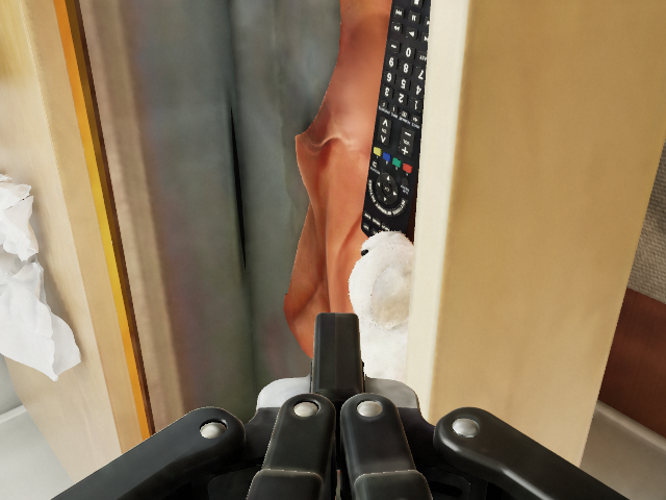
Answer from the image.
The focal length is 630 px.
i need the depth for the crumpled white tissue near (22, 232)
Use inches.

It's about 20.9 inches away.

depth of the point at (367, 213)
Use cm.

I'd estimate 50.2 centimetres.

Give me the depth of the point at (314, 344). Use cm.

It's 15.6 centimetres away.

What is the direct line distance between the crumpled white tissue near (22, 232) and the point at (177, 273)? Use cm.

Close to 18.6 centimetres.

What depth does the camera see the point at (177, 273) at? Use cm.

Around 68.7 centimetres.

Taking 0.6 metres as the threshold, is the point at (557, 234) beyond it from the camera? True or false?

False

